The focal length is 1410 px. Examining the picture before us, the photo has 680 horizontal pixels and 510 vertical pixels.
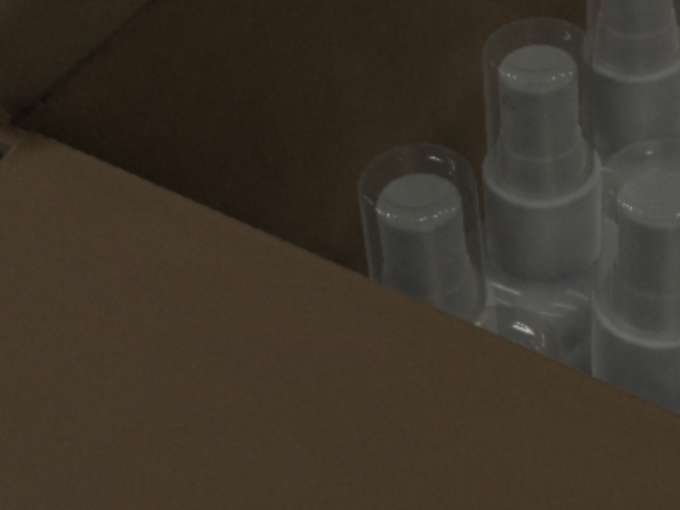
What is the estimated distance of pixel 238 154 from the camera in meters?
0.23

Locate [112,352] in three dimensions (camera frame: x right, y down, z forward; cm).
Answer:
(-2.5, 1.1, 15.8)

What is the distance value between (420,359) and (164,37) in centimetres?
7.7

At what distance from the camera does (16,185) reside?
0.580 ft

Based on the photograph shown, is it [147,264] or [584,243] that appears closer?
[147,264]

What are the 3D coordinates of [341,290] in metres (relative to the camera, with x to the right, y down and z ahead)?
(0.000, 0.004, 0.155)

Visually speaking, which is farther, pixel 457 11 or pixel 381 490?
pixel 457 11

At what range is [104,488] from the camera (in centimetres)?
14.8

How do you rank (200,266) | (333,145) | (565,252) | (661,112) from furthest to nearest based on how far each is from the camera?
(661,112) → (565,252) → (333,145) → (200,266)

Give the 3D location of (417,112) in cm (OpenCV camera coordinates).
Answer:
(1.5, -2.8, 27.4)

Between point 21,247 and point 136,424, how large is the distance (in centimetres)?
3.1

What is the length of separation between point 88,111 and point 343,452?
74mm

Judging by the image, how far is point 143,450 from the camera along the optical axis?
150mm

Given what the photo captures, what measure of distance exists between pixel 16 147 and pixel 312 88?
71 mm

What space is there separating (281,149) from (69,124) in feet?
0.17

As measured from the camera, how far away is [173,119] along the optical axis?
21.1 centimetres

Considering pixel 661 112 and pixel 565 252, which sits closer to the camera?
pixel 565 252

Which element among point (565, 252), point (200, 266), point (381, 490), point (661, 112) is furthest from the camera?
point (661, 112)

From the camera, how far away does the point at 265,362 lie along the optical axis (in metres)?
0.15

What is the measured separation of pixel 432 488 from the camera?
5.48 inches

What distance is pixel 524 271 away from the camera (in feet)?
0.91

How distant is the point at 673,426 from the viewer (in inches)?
5.38

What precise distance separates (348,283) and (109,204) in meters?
0.03
